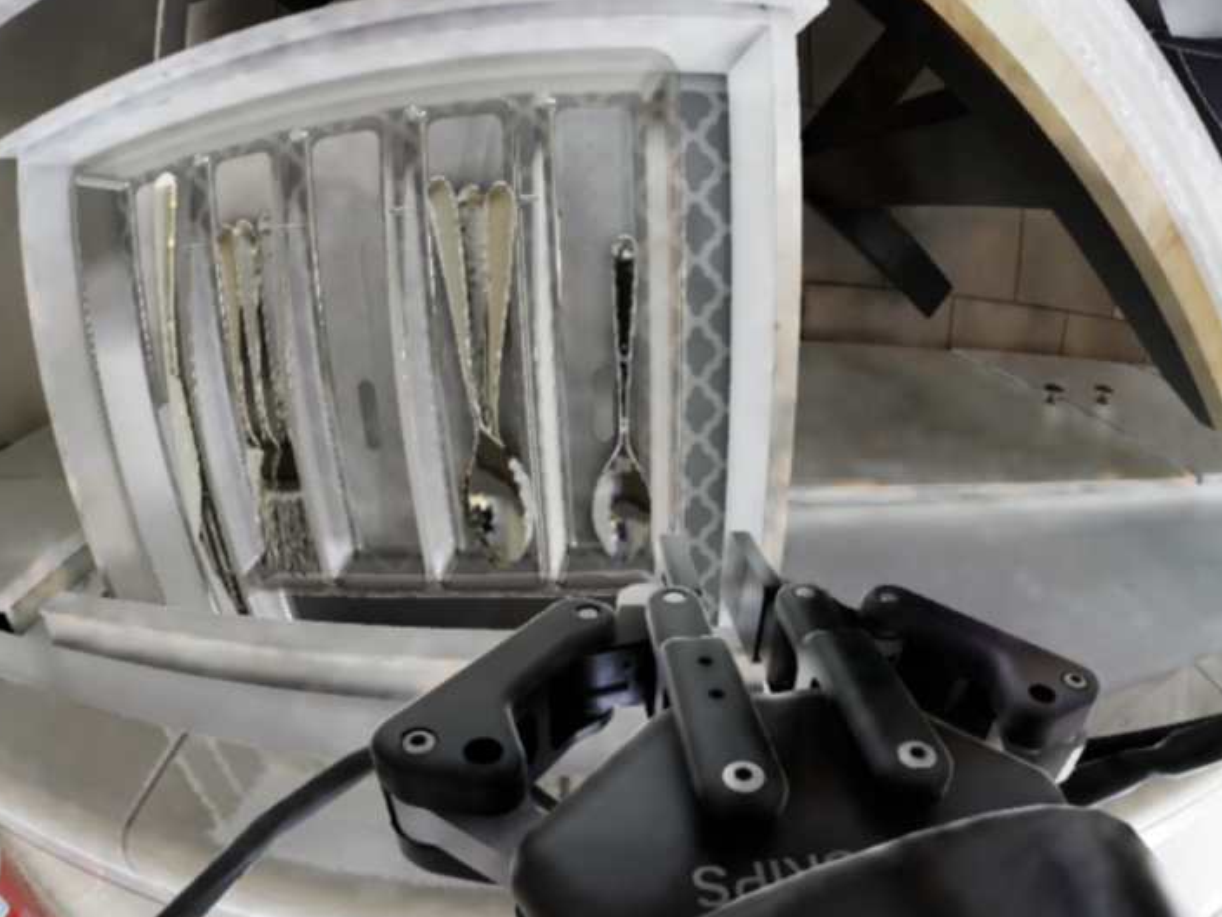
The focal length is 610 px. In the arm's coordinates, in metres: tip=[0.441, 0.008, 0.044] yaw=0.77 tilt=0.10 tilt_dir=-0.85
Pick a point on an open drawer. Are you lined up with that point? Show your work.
Open drawer: pixel (698, 14)
Spot straight below the gripper: (657, 415)
Offset right in the image ≈ 0.003 m
Offset up in the image ≈ 0.178 m
Image right, in the arm's axes = (cos(yaw), sin(yaw)) = (cos(0.77), sin(0.77)) = (0.718, 0.696)
Image up, in the arm's axes = (-sin(yaw), cos(yaw)) = (-0.696, 0.718)
Move = offset right × image right + offset up × image up = 0.003 × (0.718, 0.696) + 0.178 × (-0.696, 0.718) = (-0.122, 0.130) m
New position = tip + move = (0.441, 0.008) + (-0.122, 0.130) = (0.319, 0.138) m
Distance to move = √((-0.122)² + 0.130²) = 0.178 m
Lined up (within 0.02 m)? 0.178 ≥ 0.02, so no
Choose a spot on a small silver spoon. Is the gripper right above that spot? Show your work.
Small silver spoon: pixel (618, 527)
Spot straight below the gripper: (657, 415)
Offset right in the image ≈ -0.016 m
Offset up in the image ≈ -0.070 m
Image right, in the arm's axes = (cos(yaw), sin(yaw)) = (cos(0.77), sin(0.77)) = (0.718, 0.696)
Image up, in the arm's axes = (-sin(yaw), cos(yaw)) = (-0.696, 0.718)
Move = offset right × image right + offset up × image up = -0.016 × (0.718, 0.696) + (-0.070) × (-0.696, 0.718) = (0.037, -0.061) m
New position = tip + move = (0.441, 0.008) + (0.037, -0.061) = (0.478, -0.053) m
Distance to move = √(0.037² + (-0.061)²) = 0.071 m
Lined up (within 0.02 m)? 0.071 ≥ 0.02, so no
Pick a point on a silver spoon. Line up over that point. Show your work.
Silver spoon: pixel (495, 476)
Spot straight below the gripper: (657, 415)
Offset right in the image ≈ -0.083 m
Offset up in the image ≈ -0.037 m
Image right, in the arm's axes = (cos(yaw), sin(yaw)) = (cos(0.77), sin(0.77)) = (0.718, 0.696)
Image up, in the arm's axes = (-sin(yaw), cos(yaw)) = (-0.696, 0.718)
Move = offset right × image right + offset up × image up = -0.083 × (0.718, 0.696) + (-0.037) × (-0.696, 0.718) = (-0.034, -0.084) m
New position = tip + move = (0.441, 0.008) + (-0.034, -0.084) = (0.407, -0.076) m
Distance to move = √((-0.034)² + (-0.084)²) = 0.091 m
Lined up before the move (within 0.02 m)? 0.091 ≥ 0.02, so no
